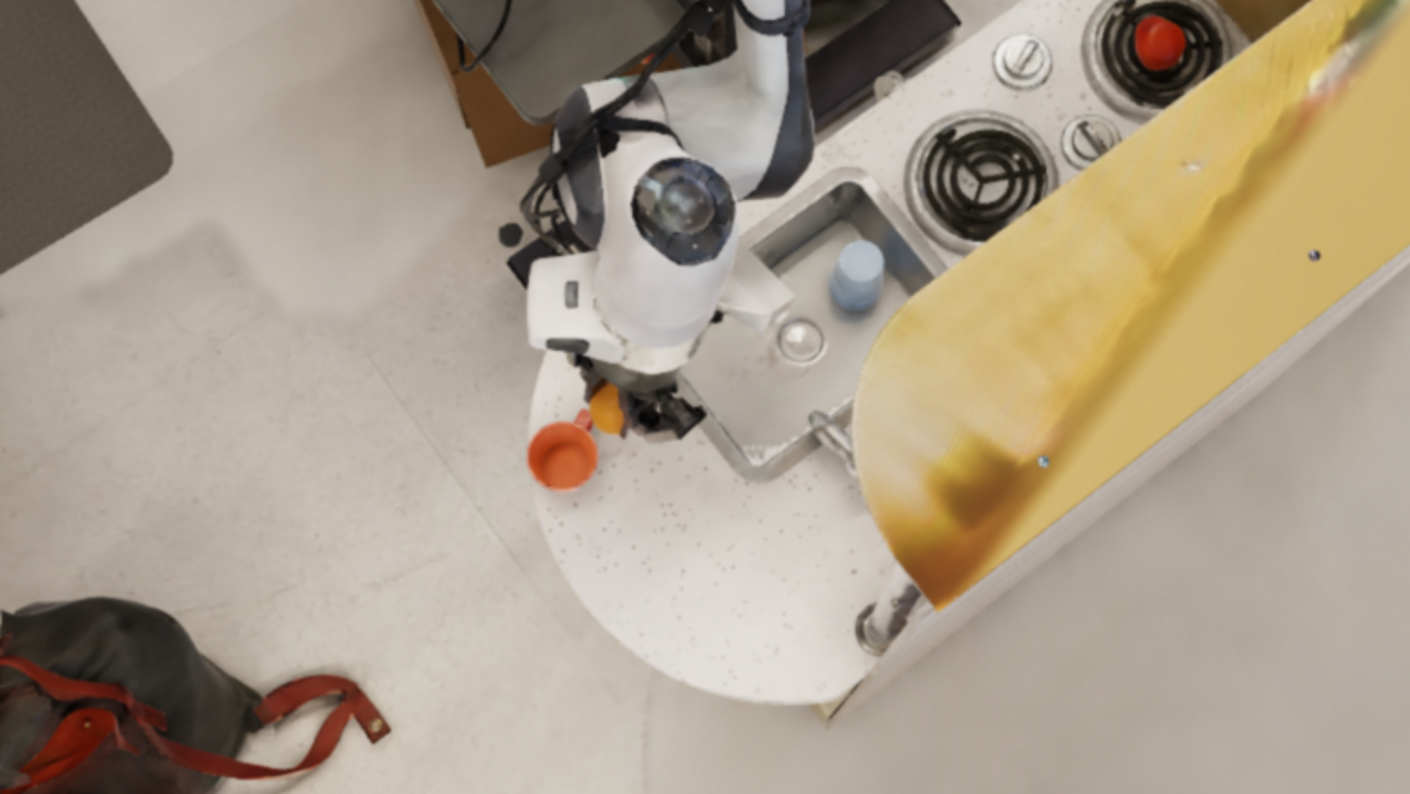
how far away is the orange cup located at (567, 444) from the camera in this shot
In feet, please. Return JSON. -> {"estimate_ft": 5.4}
Does a 0.1 ft opening suffice to grasp the orange cup located at (567, 444) across its width? Return JSON. -> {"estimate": false}
need distance the orange cup located at (567, 444) to the blue cup located at (856, 275)
In feet, please. Return JSON. -> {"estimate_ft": 0.9}
